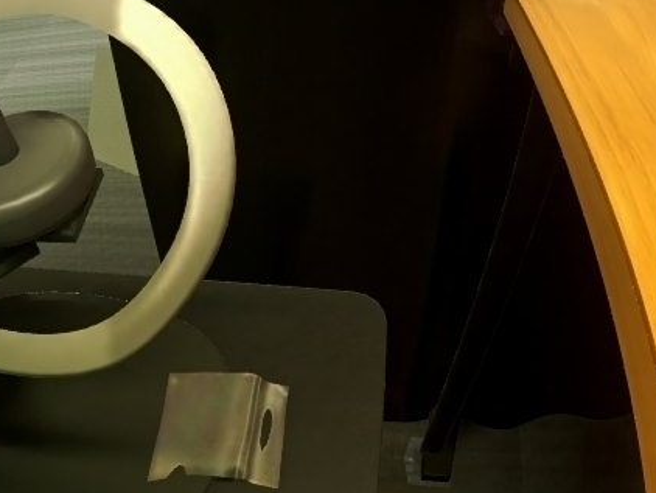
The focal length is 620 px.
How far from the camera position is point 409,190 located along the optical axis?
2.474 feet

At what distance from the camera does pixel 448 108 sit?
66.1 centimetres

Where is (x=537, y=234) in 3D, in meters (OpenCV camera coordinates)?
(0.283, -0.020, 0.806)

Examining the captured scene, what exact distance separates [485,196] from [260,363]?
23.40 inches

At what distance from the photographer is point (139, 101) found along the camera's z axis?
605 millimetres

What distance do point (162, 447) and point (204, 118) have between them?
113mm

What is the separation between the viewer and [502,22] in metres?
0.449

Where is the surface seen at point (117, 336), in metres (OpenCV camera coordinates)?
(-0.049, 0.021, 0.137)

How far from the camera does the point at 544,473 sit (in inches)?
41.16

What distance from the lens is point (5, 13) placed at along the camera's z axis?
124mm

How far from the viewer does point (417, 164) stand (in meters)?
0.722

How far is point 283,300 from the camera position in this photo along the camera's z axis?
241mm

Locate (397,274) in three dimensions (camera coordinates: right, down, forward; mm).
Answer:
(98, 39, 873)

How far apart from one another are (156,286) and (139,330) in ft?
0.036

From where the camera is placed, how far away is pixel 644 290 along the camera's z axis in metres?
0.231

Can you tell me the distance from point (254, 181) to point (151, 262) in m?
0.723

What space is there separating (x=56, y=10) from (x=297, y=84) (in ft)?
1.682
